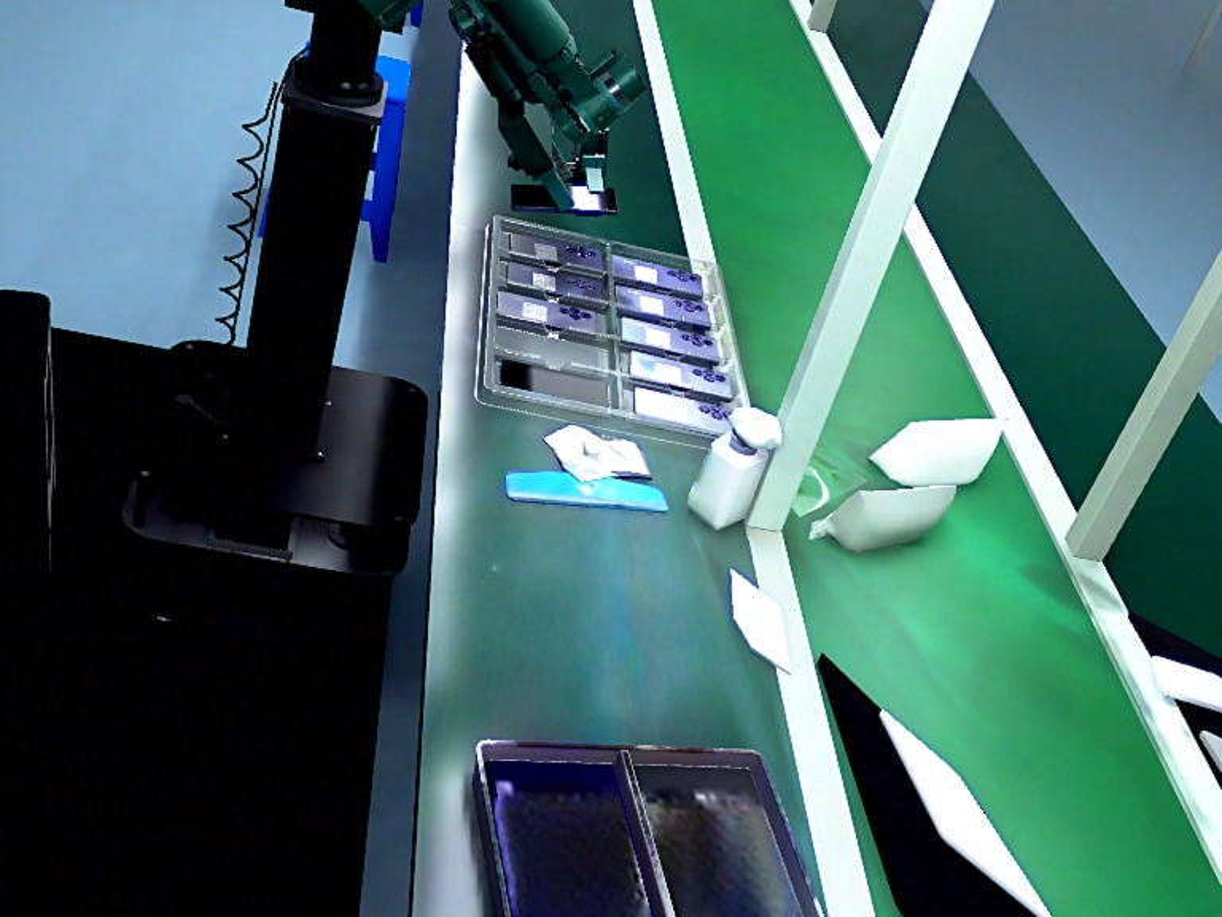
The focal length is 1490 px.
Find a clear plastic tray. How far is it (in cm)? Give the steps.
Location: (564, 344)
Opposite edges: (480, 308), (741, 360)
Span in the image = sqrt((741 - 480)^2 + (360 - 308)^2) = 266 px
Real span: about 42.6 cm
Depth = focal length * real span / span in the image = 1490 * 42.6 / 266 = 238.6 cm
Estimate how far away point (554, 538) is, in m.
1.93
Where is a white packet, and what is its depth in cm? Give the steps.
Location: (872, 515)
Opposite edges: (811, 524), (941, 516)
Span in the image = sqrt((941 - 811)^2 + (524 - 516)^2) = 130 px
Real span: about 19.2 cm
Depth = focal length * real span / span in the image = 1490 * 19.2 / 130 = 220.1 cm
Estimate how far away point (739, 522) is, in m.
2.07
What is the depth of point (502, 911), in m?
1.38
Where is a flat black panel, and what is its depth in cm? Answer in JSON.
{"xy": [934, 889], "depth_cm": 157.9}
